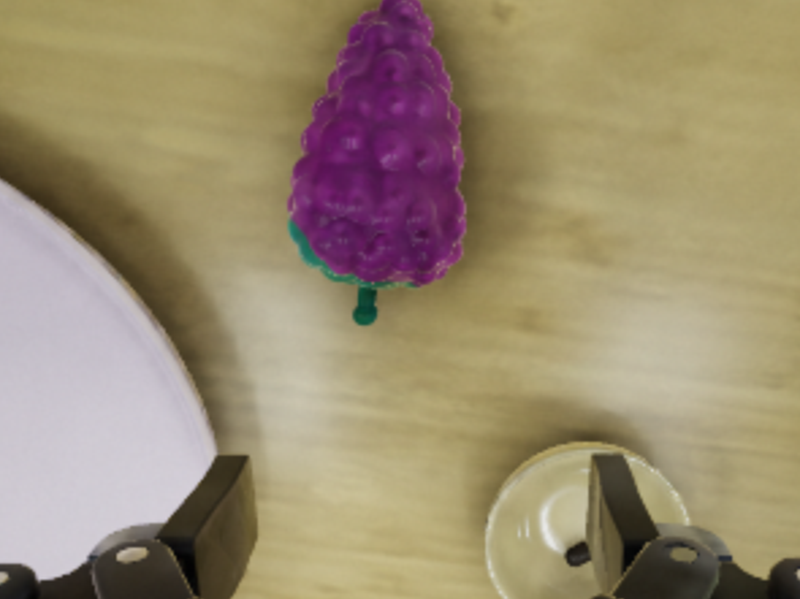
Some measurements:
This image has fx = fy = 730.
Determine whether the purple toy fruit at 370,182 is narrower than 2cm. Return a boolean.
False

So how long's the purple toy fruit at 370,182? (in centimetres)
8.0cm

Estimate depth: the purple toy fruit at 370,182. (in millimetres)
179mm

